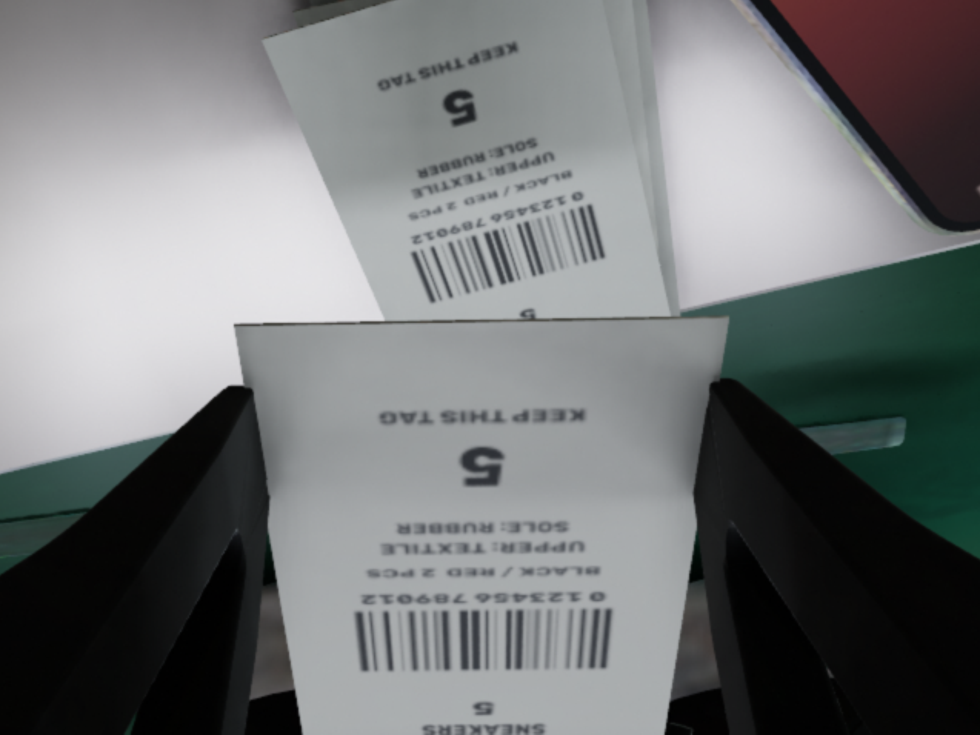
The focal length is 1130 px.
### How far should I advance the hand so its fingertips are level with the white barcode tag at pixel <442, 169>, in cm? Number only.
6.3

